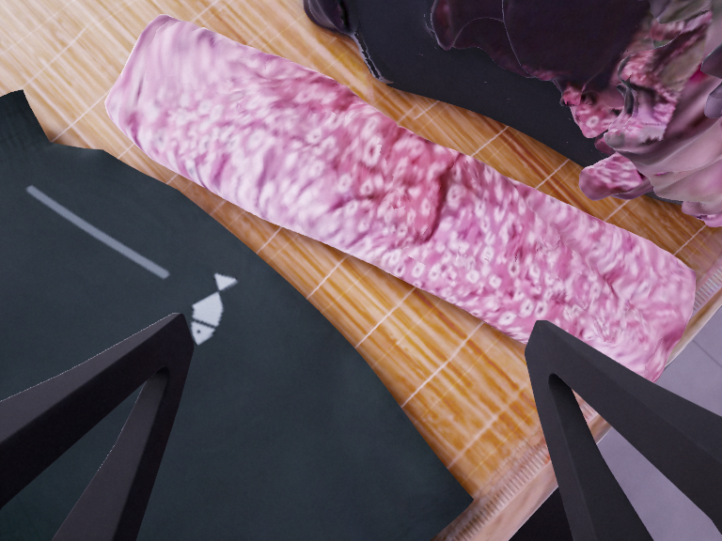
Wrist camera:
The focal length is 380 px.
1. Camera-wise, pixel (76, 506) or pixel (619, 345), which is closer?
Pixel (76, 506).
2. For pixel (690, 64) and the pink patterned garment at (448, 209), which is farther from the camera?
The pink patterned garment at (448, 209).
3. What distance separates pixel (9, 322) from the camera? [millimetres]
Approx. 320 mm.
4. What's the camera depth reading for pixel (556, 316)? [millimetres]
Approx. 298 mm.
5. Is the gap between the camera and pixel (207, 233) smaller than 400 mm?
Yes.
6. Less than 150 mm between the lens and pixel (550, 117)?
No.
